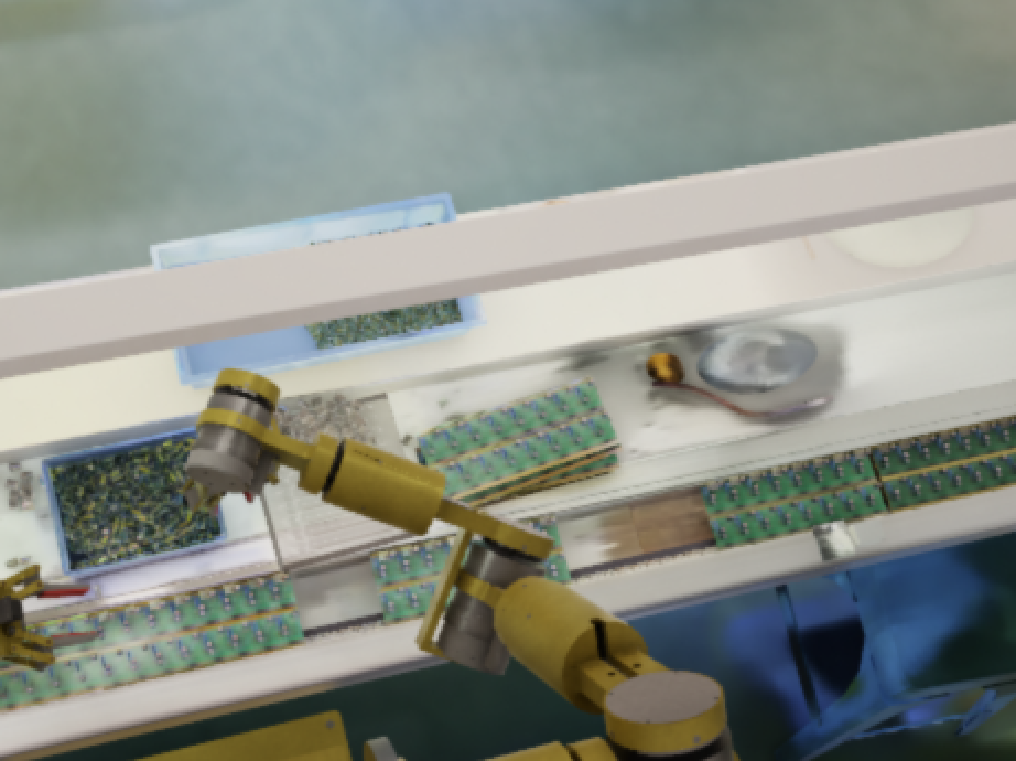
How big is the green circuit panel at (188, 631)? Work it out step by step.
Actual span ≈ 24.3 cm
Edges: (97, 652), (297, 607)
Span in pixels = √((297 - 97)² + (652 - 607)²) = 205 px
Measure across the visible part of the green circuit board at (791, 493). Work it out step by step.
Actual span ≈ 9.3 cm
Edges: (785, 465), (800, 533)
Span in pixels = √((800 - 785)² + (533 - 465)²) = 70 px
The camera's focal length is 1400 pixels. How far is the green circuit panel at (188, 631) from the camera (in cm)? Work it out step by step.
Depth = focal length × actual span / span in pixels = 1400 × 24.3 / 205 = 166.0 cm
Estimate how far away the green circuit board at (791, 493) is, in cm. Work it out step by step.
Depth = focal length × actual span / span in pixels = 1400 × 9.3 / 70 = 186.0 cm
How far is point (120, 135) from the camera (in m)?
2.723
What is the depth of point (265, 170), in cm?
274.0
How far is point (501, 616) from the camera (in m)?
1.289
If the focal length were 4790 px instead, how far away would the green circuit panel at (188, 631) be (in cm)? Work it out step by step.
Depth = focal length × actual span / span in pixels = 4790 × 24.3 / 205 = 567.8 cm
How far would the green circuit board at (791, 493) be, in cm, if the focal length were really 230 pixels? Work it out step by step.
Depth = focal length × actual span / span in pixels = 230 × 9.3 / 70 = 30.6 cm
